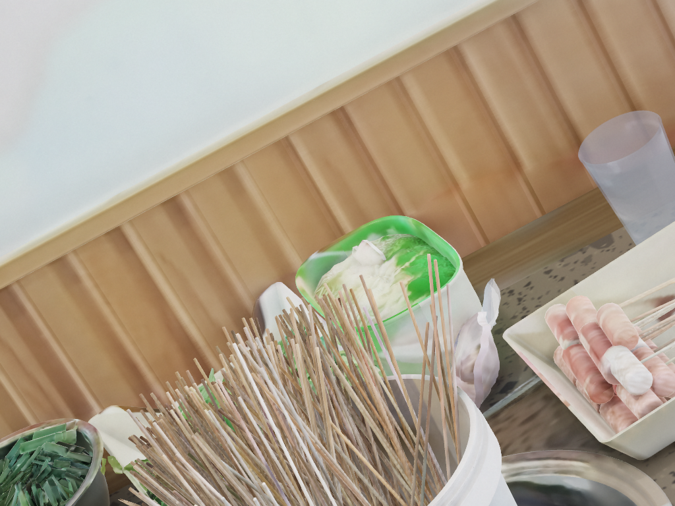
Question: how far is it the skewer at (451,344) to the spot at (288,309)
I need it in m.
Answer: about 0.55 m

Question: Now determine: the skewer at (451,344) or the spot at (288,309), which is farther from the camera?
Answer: the spot at (288,309)

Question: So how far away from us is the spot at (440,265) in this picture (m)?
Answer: about 2.43 m

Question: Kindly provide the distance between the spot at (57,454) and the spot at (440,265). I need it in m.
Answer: about 0.41 m

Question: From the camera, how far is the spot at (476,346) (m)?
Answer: about 2.34 m

